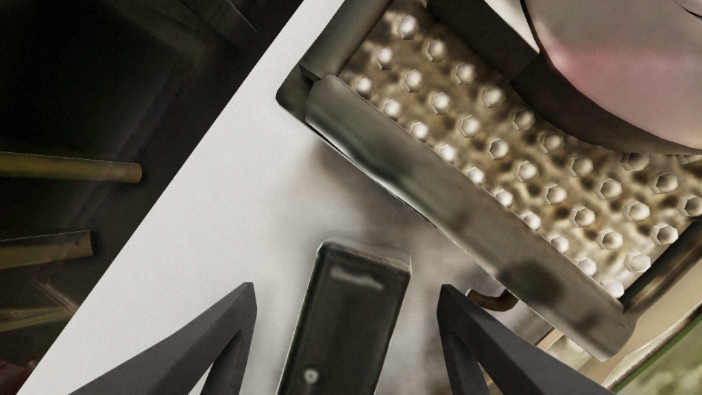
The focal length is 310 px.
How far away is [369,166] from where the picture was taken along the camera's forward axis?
67 millimetres

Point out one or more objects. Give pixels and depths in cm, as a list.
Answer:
- dark rectangular box (356, 315): 11.1 cm

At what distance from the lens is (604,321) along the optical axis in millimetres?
66

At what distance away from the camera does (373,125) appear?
0.07 meters

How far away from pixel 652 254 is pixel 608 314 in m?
0.02

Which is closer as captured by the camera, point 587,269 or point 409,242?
point 587,269

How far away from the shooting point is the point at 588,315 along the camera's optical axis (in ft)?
0.22

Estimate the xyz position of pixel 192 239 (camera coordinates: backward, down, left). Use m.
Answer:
(-0.136, 0.018, 0.070)

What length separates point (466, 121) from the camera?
0.07 m

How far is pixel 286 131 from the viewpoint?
127 millimetres

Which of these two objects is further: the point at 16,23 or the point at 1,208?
the point at 1,208

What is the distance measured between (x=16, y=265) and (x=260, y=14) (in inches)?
20.85

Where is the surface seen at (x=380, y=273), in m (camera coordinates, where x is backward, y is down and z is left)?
(-0.109, 0.027, -0.010)

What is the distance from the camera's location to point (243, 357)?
95 millimetres

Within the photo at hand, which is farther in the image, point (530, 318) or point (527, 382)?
point (530, 318)

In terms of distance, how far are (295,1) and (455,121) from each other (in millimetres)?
534

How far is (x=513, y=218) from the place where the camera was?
0.07 metres

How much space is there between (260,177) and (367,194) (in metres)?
0.05
